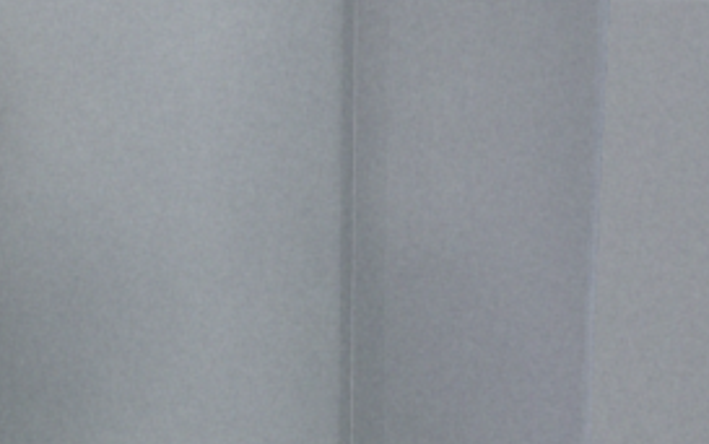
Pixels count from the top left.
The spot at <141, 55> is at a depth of 21.9 cm.
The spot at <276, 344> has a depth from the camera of 24.3 cm.
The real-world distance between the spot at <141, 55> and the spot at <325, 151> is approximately 5.3 cm.
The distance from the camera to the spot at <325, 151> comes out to 24.5 cm.
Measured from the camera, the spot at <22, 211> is 20.9 cm away.
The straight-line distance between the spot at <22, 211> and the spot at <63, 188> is 1.1 cm.
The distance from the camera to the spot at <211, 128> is 22.9 cm.
